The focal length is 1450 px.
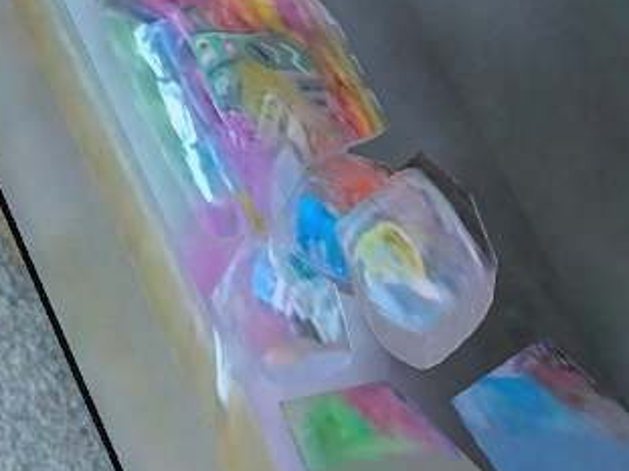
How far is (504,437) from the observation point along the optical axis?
1.103 meters

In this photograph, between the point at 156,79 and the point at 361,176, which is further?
the point at 361,176

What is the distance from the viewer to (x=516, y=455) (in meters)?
1.105

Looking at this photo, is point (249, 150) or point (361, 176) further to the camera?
point (361, 176)

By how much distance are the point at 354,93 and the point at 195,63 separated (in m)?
0.157

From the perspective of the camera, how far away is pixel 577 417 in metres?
1.170

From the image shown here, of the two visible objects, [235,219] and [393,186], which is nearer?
[235,219]

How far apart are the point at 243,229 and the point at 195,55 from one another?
0.451ft

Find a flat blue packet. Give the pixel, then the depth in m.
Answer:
[551,469], 1.121 m

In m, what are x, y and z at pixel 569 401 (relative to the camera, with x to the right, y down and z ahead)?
(0.205, 0.133, 1.174)

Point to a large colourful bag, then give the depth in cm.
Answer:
(209, 79), 106.7 cm

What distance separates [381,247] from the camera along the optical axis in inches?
42.23

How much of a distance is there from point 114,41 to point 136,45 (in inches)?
0.64

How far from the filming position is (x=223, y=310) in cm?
100.0

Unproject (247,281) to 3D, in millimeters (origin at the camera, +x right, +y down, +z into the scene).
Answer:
(-47, 33, 1016)

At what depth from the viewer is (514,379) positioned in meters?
1.146

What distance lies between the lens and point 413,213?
3.636ft

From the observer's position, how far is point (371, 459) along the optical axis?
1.018m
